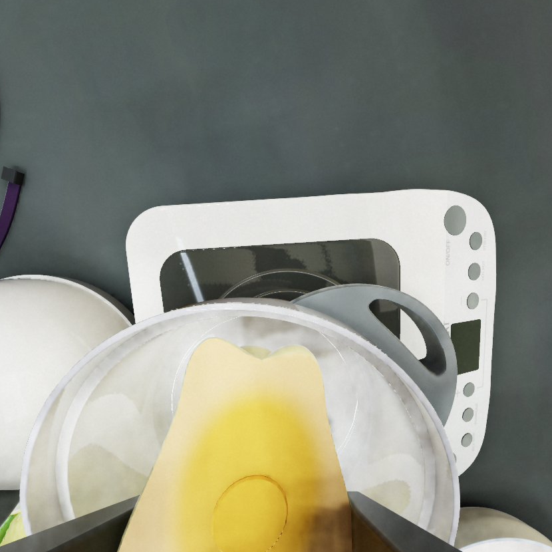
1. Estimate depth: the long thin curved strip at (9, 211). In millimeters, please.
159mm
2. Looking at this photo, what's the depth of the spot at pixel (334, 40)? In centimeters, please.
14.5cm
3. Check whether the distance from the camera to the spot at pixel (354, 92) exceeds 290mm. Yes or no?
no
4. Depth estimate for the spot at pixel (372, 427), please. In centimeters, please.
10.3cm
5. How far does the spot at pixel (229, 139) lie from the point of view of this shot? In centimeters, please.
15.1cm
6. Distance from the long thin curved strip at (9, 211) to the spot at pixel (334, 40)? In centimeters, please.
20.9cm
